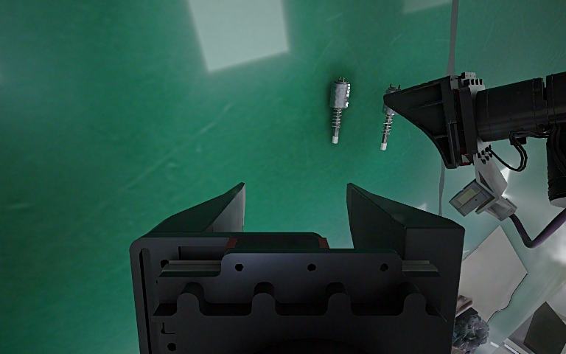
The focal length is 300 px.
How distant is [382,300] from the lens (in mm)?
85

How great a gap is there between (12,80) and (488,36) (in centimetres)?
66.6

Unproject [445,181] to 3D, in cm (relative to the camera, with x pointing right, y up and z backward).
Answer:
(33.9, -0.8, -62.6)

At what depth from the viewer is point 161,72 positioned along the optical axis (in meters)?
0.295

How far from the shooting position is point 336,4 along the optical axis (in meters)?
0.360

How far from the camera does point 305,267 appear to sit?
83 millimetres

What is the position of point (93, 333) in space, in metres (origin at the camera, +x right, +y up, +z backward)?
(-0.227, -0.187, -0.359)

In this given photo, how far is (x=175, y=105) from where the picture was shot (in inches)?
12.28

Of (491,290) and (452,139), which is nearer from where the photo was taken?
(452,139)

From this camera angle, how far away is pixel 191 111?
0.322m

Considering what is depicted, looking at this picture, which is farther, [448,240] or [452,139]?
[452,139]

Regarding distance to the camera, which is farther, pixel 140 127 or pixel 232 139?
pixel 232 139

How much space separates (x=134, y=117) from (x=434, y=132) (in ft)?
1.084

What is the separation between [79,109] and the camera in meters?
0.273

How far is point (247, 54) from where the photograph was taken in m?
0.330

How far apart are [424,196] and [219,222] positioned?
0.582m

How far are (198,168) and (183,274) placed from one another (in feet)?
0.906

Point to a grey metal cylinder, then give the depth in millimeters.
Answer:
(342, 96), 385 millimeters
